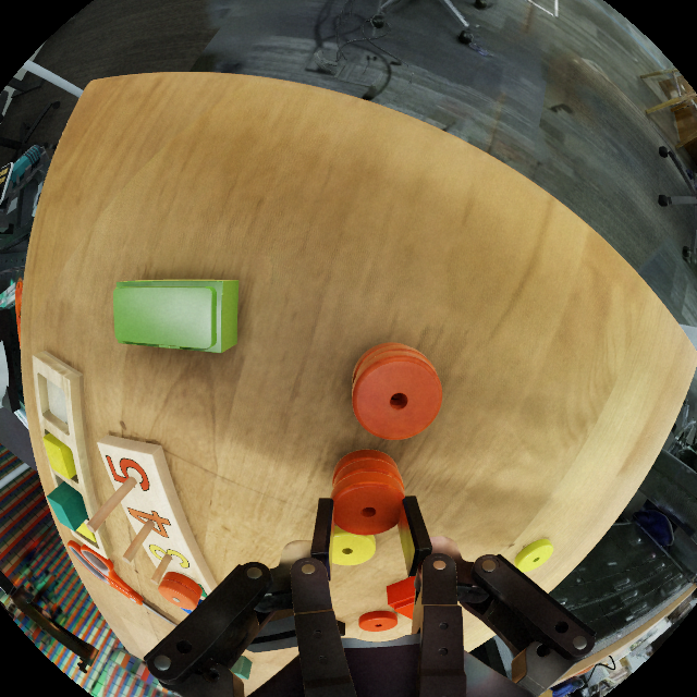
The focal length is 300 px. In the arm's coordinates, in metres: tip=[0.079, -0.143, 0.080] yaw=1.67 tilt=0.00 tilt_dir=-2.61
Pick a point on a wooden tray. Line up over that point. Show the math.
Wooden tray: at (71, 428)
Going straight down, the gripper lands at: (365, 474)
Error right in the image ≈ -0.206 m
Error up in the image ≈ 0.019 m
Image right, in the arm's axes = (cos(yaw), sin(yaw)) = (cos(1.67), sin(1.67)) = (-0.099, 0.995)
Image up, in the arm's axes = (-sin(yaw), cos(yaw)) = (-0.995, -0.099)
Move = error right × image right + error up × image up = -0.206 × (-0.099, 0.995) + 0.019 × (-0.995, -0.099) = (0.001, -0.207) m
Goal = tip + move = (0.079, -0.143) + (0.001, -0.207) = (0.080, -0.350) m
Length of the move = √(0.001² + (-0.207)²) = 0.207 m
Lined up to begin with (within 0.02 m)? 0.207 ≥ 0.02, so no
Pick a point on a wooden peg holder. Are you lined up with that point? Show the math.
Wooden peg holder: at (173, 540)
Going straight down, the gripper lands at: (365, 474)
Error right in the image ≈ -0.140 m
Error up in the image ≈ -0.071 m
Image right, in the arm's axes = (cos(yaw), sin(yaw)) = (cos(1.67), sin(1.67)) = (-0.099, 0.995)
Image up, in the arm's axes = (-sin(yaw), cos(yaw)) = (-0.995, -0.099)
Move = error right × image right + error up × image up = -0.140 × (-0.099, 0.995) + (-0.071) × (-0.995, -0.099) = (0.085, -0.132) m
Goal = tip + move = (0.079, -0.143) + (0.085, -0.132) = (0.164, -0.275) m
Length of the move = √(0.085² + (-0.132)²) = 0.157 m
Lined up (within 0.02 m)? 0.157 ≥ 0.02, so no
